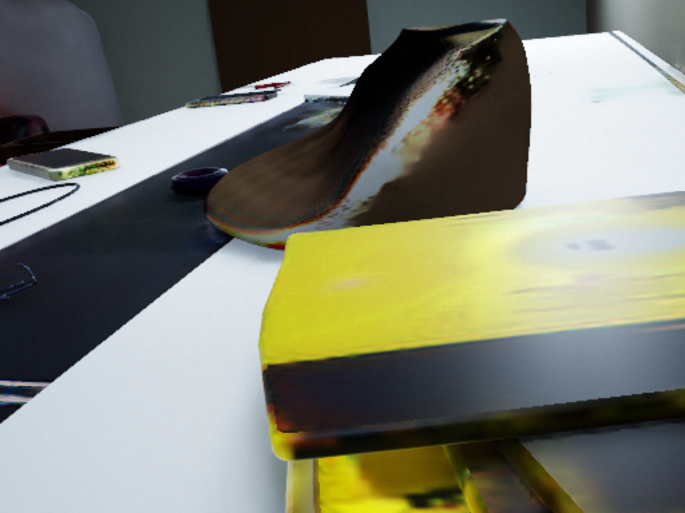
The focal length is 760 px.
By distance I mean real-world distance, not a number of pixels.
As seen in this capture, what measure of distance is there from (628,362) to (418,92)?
263 mm

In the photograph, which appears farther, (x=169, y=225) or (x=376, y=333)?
(x=169, y=225)

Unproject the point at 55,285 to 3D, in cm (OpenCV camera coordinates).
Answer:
(-16.7, 1.7, 44.1)

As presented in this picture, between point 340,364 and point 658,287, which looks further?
point 658,287

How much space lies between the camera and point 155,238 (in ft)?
1.694

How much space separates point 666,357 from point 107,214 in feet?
1.617

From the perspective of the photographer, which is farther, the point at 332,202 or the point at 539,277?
the point at 332,202

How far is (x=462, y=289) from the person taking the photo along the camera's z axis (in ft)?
0.834

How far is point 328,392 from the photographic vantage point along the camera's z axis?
19.6cm

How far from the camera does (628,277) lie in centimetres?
24.8

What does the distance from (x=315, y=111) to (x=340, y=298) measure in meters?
0.861

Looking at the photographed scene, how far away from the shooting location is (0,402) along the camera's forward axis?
302 mm

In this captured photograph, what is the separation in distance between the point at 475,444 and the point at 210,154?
67.8 centimetres

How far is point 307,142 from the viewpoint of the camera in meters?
0.532

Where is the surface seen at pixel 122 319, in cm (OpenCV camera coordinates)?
(-10.9, 3.1, 37.5)

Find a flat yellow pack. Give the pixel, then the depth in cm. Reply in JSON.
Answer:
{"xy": [506, 346], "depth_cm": 20.9}

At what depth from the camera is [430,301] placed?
0.811 ft

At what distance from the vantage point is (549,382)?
7.39 inches
